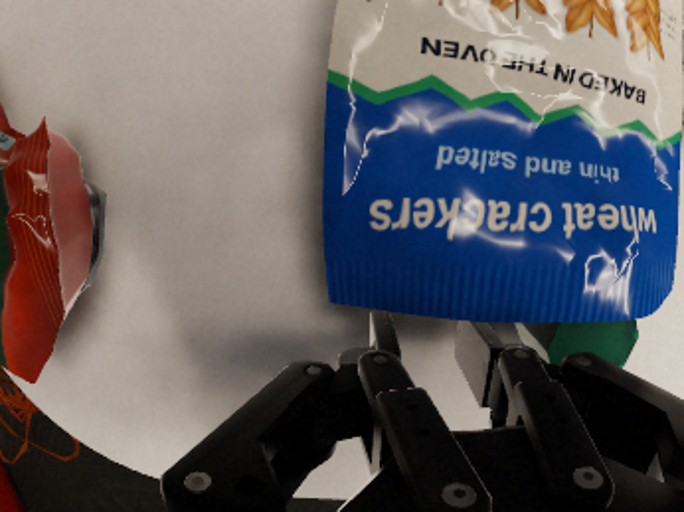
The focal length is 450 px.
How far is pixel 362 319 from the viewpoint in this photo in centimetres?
18.2

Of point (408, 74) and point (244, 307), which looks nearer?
point (408, 74)

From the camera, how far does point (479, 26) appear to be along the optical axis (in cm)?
13.1

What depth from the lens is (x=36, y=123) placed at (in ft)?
0.527

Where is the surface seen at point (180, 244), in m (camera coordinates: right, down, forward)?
(-0.065, -0.005, 0.175)

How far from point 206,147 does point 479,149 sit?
0.328 ft

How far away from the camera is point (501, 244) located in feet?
0.439

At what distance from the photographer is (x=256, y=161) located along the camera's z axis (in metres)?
0.166

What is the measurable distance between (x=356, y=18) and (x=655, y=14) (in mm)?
109

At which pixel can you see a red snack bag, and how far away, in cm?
[2,216], 14.3 cm

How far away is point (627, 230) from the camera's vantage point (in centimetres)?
12.2

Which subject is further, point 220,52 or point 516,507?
point 220,52

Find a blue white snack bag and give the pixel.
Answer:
[477,135]

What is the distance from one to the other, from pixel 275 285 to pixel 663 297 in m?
0.146

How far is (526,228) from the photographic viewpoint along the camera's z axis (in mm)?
132

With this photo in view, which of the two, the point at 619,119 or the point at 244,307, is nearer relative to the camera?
the point at 619,119

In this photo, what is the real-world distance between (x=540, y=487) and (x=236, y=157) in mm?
147

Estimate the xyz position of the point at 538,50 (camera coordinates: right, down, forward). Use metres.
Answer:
(0.064, -0.070, 0.130)

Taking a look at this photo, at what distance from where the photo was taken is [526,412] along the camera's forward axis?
0.091 metres
